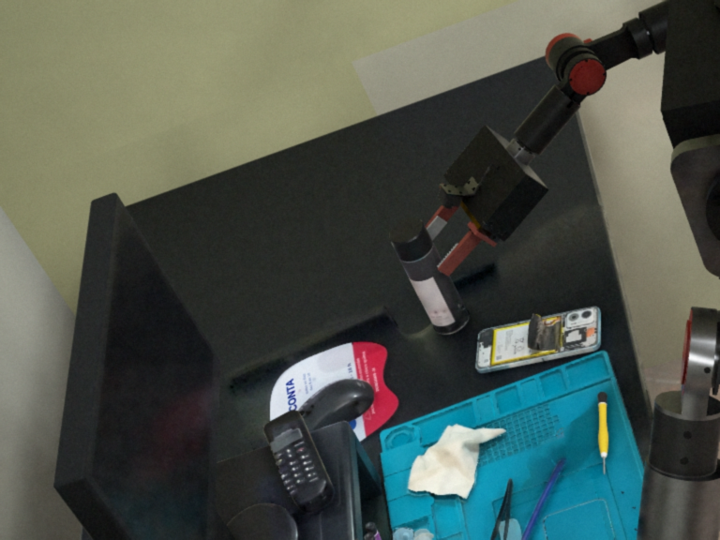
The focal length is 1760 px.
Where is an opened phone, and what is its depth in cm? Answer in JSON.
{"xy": [556, 327], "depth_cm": 224.7}
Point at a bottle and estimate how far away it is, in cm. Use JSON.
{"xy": [426, 282], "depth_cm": 227.3}
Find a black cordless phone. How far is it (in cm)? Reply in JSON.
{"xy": [302, 486], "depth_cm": 203.1}
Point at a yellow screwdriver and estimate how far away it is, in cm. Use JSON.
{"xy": [602, 405], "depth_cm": 210.7}
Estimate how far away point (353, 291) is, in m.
2.478
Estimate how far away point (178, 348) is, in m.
1.984
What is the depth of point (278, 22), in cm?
267.7
